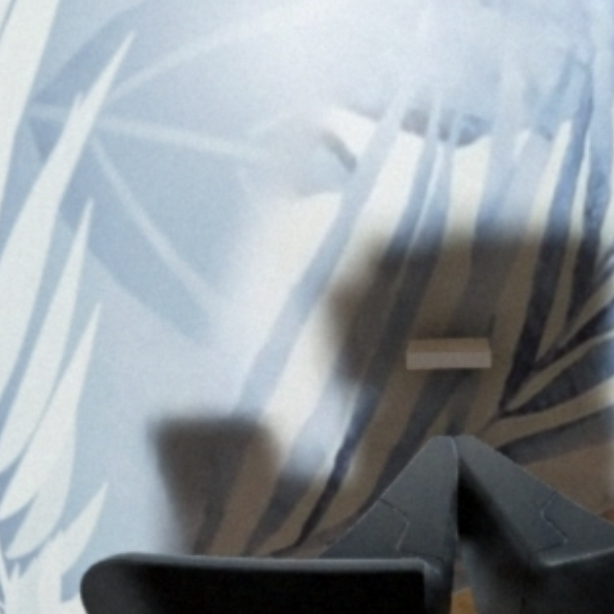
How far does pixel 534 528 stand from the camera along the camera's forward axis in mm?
54

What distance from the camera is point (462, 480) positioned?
8.3cm

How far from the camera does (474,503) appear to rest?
0.244 feet

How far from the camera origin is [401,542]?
0.183 ft

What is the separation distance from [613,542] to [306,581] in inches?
1.56

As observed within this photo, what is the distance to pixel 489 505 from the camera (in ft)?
0.214

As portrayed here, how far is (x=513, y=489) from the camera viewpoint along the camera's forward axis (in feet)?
0.221

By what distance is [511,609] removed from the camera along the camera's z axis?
5.5 centimetres

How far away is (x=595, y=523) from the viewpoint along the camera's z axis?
0.053 meters

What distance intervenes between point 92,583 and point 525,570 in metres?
0.046

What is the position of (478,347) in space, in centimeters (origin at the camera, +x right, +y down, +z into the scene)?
(4.0, 0.9, 11.7)

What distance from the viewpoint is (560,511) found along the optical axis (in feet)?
0.190

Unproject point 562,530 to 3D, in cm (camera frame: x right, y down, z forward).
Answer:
(3.0, 2.7, 5.3)

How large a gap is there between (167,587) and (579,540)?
0.150ft

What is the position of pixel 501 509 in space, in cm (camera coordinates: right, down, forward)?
(2.6, 2.7, 6.1)
